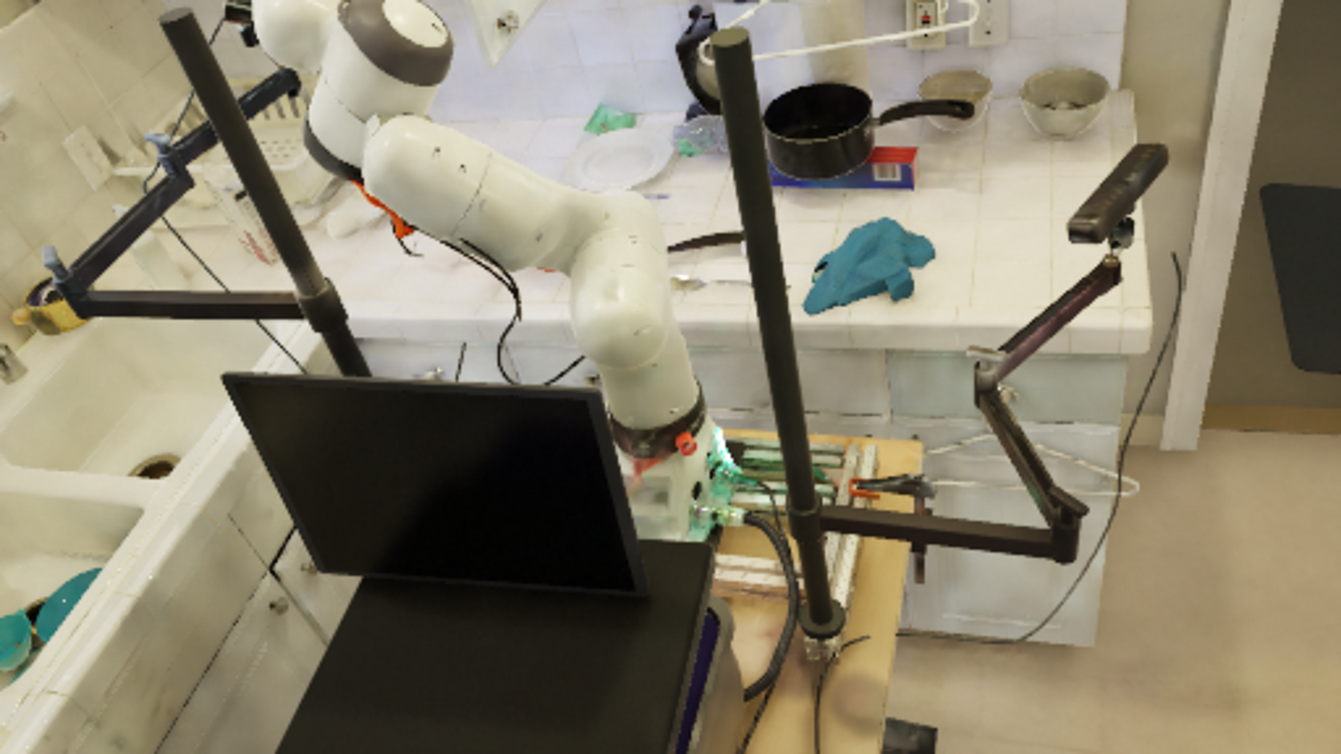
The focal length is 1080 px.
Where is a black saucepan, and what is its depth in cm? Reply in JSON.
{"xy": [815, 129], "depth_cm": 191.6}
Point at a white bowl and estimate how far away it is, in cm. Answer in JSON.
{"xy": [1075, 106], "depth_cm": 188.1}
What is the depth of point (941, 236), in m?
1.71
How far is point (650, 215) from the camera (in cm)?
123.6
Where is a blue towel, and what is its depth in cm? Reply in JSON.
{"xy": [868, 263], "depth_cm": 162.9}
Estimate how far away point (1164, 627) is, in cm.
214.7
